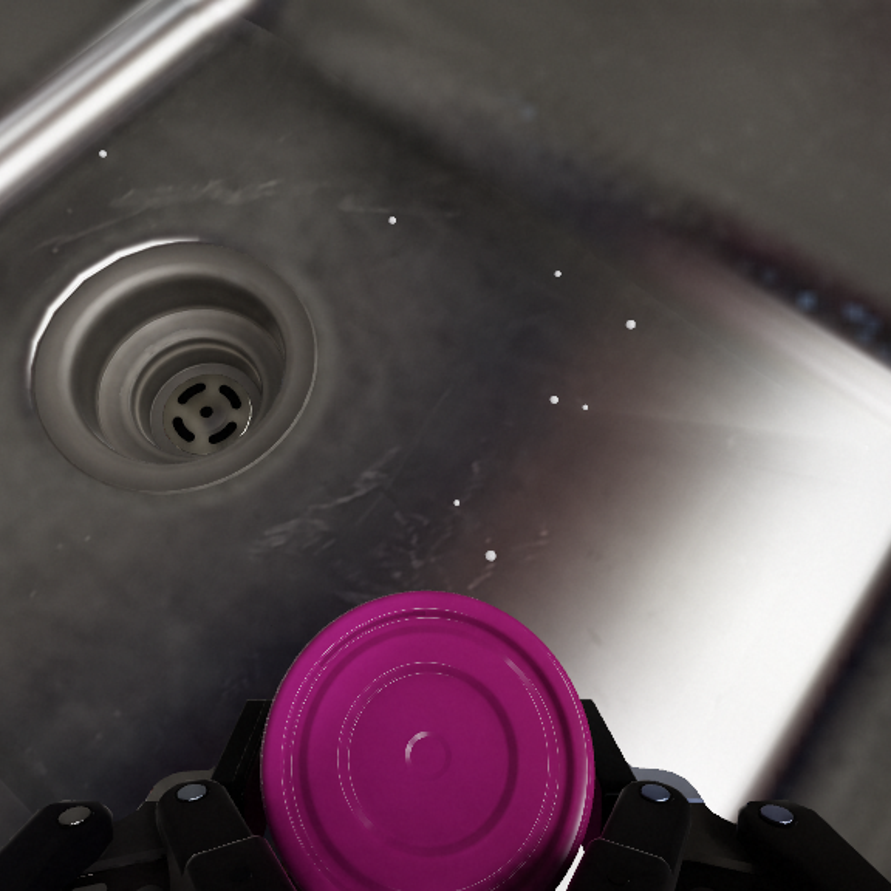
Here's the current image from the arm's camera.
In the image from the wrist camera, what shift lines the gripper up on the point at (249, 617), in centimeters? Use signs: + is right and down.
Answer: [-5.6, -0.1]
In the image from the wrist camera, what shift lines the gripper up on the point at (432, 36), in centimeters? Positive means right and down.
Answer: [0.9, -22.7]
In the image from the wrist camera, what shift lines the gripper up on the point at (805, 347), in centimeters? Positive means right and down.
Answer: [15.1, -9.3]
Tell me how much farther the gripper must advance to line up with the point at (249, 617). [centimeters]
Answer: 7.4
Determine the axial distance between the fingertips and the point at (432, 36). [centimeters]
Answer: 16.7
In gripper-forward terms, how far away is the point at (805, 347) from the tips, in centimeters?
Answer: 11.7
